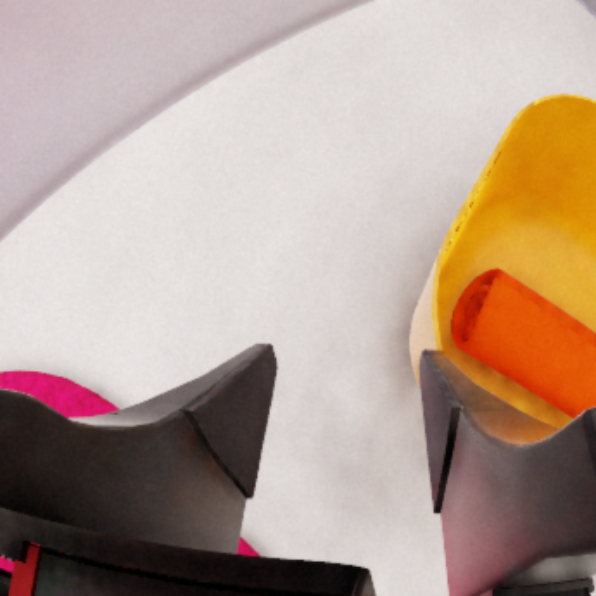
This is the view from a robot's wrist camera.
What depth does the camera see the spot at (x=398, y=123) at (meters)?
0.349 meters or so.
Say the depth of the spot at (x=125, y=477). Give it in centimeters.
Close to 6.9 centimeters.
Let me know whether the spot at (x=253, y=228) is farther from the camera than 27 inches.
No.
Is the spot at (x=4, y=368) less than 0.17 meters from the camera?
No.
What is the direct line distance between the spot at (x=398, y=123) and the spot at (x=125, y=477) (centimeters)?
34.2 centimeters or so.
